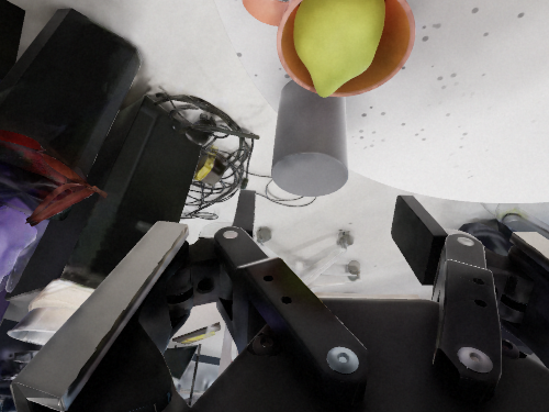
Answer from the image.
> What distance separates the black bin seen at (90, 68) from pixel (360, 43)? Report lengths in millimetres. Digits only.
779
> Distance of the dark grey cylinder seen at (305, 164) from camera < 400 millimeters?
Yes
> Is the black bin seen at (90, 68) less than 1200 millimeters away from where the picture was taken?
Yes
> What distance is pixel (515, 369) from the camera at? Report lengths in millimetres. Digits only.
77
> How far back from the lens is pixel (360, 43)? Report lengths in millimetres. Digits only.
144
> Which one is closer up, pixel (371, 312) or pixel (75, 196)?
pixel (371, 312)
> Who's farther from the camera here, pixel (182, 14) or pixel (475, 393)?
pixel (182, 14)
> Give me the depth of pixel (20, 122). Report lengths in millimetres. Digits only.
631
